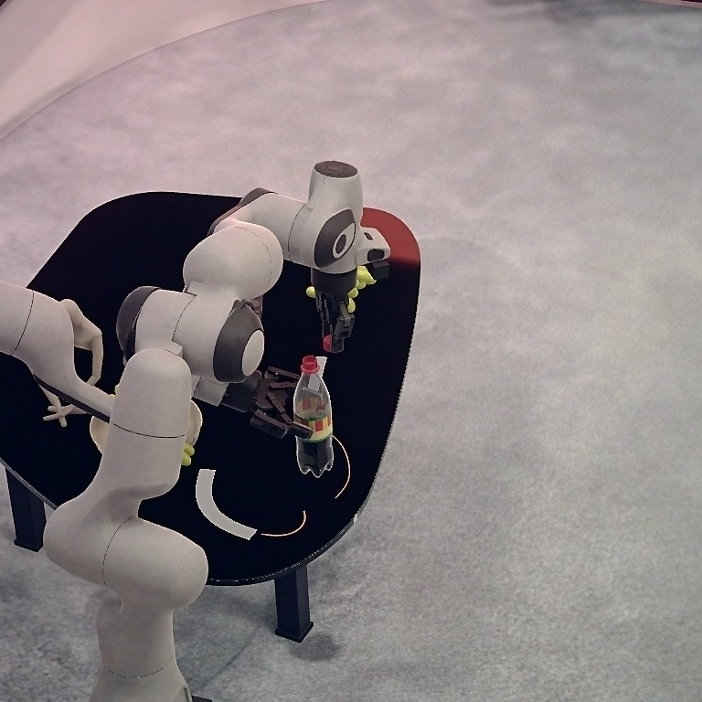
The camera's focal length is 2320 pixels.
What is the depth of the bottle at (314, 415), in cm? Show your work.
Actual size ≈ 6.3 cm
Endpoints: (294, 417), (331, 415)
Size in pixels = √((331 - 294)² + (417 - 415)²) = 37 px
Depth = focal length · actual size / size in pixels = 2320 · 6.3 / 37 = 395.0 cm
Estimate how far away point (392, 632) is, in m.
4.21
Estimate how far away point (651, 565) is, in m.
4.33
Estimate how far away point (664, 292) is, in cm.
501.7
